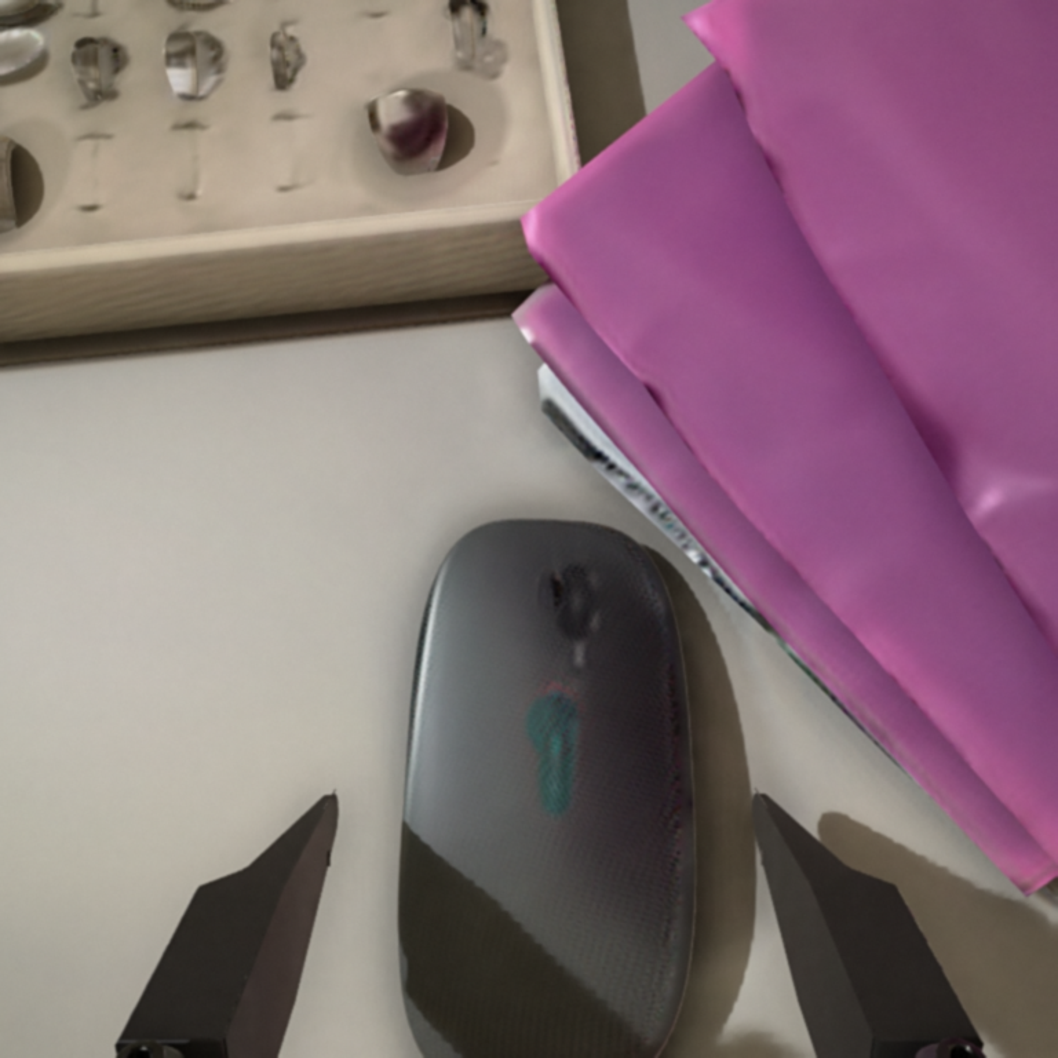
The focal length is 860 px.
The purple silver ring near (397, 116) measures 1.6 cm across.
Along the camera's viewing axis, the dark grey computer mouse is 15.8 cm out.
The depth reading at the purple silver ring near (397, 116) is 18.3 cm.
